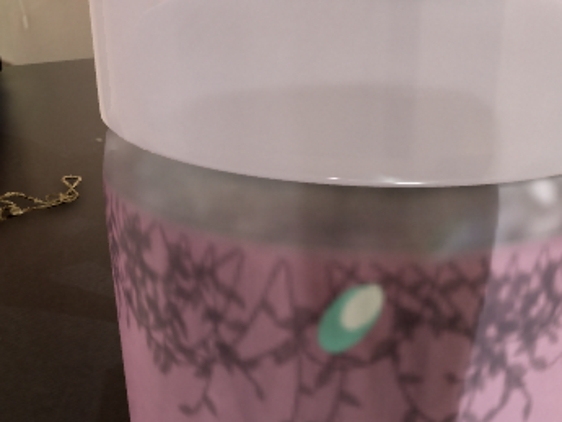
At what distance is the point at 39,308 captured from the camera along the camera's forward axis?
1.060 ft

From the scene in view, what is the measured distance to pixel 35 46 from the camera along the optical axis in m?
1.185

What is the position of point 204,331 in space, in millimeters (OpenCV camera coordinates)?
(-6, 10, 59)

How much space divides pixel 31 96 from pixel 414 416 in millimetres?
687

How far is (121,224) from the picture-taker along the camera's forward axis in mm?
64

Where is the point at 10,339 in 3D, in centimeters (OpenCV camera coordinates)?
(-10.4, 5.1, 29.9)

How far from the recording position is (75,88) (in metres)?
0.729

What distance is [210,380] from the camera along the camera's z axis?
60mm

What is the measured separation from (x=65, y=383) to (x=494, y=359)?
239 mm

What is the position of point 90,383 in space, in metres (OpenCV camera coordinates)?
(-0.067, 0.062, 0.269)

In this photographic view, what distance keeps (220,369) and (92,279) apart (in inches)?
11.86

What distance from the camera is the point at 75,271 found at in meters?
0.357

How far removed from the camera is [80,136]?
576 millimetres

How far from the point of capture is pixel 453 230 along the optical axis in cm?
5.2

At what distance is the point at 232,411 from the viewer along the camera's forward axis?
0.197 feet
